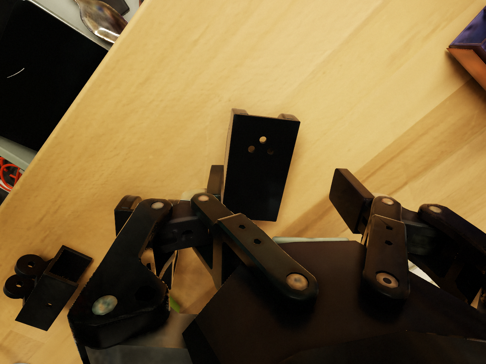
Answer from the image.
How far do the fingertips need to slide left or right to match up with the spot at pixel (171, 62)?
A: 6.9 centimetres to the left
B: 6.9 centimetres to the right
A
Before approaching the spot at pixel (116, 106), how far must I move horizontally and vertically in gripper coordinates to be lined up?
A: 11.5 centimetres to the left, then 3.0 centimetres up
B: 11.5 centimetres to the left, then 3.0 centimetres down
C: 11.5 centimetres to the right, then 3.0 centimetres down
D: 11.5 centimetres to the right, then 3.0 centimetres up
A
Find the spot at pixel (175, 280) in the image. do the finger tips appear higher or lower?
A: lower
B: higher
B
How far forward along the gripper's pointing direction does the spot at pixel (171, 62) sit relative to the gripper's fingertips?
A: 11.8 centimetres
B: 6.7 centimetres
B
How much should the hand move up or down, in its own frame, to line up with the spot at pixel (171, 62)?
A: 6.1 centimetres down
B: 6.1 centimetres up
B
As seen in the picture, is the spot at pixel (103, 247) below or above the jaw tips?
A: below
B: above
A
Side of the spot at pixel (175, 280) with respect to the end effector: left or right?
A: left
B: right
A
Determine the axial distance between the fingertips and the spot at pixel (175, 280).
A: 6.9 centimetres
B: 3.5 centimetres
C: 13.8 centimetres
A
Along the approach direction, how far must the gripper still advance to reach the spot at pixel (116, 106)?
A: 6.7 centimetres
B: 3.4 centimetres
A
